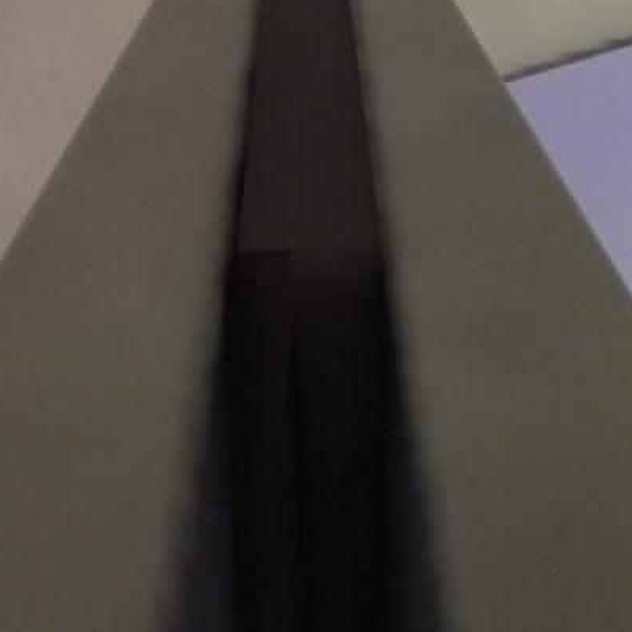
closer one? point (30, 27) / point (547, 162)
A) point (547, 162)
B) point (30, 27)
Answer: A
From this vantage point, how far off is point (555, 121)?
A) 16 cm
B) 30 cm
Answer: A
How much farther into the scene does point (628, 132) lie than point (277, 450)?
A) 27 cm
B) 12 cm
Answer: B
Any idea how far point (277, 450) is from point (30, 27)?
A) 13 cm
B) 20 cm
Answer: A
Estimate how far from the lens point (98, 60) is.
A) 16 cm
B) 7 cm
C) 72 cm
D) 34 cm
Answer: A
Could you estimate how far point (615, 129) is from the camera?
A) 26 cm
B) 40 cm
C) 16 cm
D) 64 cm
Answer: C
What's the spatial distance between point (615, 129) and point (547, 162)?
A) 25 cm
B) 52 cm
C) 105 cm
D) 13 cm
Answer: D
